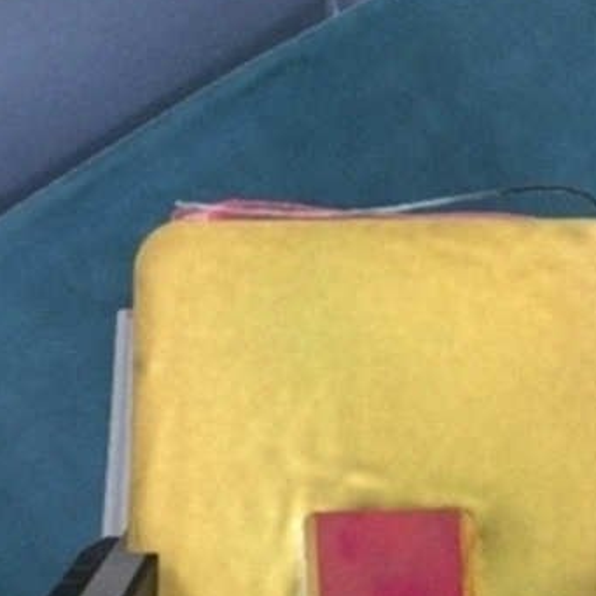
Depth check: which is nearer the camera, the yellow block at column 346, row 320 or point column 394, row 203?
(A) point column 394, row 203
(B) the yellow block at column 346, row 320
B
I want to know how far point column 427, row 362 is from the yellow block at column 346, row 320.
1.2 cm
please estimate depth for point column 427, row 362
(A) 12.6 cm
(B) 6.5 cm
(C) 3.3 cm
A
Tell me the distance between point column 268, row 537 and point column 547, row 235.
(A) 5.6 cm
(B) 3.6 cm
A
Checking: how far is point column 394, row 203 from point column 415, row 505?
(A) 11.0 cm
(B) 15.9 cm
A
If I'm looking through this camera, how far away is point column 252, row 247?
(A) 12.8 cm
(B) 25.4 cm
A
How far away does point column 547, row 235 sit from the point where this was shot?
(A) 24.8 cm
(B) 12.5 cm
B
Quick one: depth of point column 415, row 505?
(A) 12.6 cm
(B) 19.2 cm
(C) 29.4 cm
A
